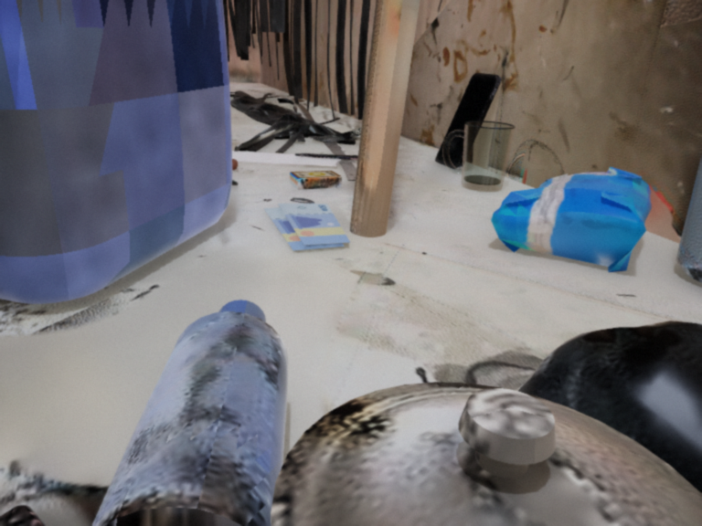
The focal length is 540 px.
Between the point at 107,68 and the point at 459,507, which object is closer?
the point at 459,507

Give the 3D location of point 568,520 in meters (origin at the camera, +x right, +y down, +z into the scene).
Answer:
(0.039, 0.047, 0.098)

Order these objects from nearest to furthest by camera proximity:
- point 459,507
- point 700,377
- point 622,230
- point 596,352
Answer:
point 459,507, point 700,377, point 596,352, point 622,230

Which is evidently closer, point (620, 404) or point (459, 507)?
point (459, 507)

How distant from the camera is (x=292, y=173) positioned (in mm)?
716

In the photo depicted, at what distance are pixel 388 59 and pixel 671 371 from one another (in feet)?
1.211

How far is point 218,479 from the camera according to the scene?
16.4 cm

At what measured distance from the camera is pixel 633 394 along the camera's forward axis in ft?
0.634

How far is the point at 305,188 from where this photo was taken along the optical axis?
70.0 cm

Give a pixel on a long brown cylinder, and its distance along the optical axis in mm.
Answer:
[389,71], 483 mm

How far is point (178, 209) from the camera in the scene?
452mm

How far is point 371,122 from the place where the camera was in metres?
0.502

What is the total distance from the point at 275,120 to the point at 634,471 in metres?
1.162

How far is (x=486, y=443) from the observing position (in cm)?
10.0

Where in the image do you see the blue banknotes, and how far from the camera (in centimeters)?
(319,228), 54.2 centimeters

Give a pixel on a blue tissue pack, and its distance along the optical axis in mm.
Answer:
(579,230), 479 mm

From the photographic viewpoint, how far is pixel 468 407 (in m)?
0.106

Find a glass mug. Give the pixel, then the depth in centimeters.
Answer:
(493, 151), 70.6 centimeters

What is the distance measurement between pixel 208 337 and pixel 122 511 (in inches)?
3.69

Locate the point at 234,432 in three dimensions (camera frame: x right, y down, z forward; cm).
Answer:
(-4.0, 5.8, 18.5)

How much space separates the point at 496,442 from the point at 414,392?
5.0 cm
